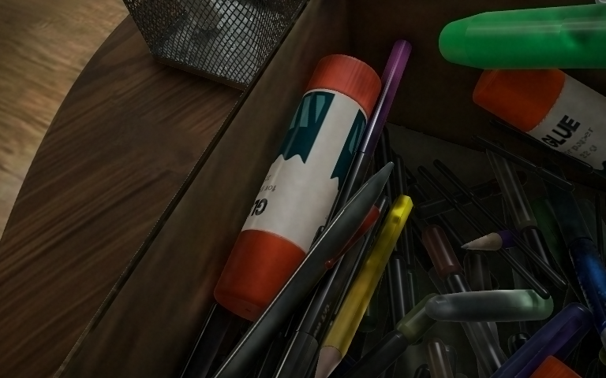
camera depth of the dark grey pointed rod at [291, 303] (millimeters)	230
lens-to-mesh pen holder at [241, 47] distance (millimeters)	402
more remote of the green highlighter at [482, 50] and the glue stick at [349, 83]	glue stick
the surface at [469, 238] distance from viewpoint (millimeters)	319
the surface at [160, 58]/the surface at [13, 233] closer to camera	surface at [13, 233]
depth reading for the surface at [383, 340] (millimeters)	254
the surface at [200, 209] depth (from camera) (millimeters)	226
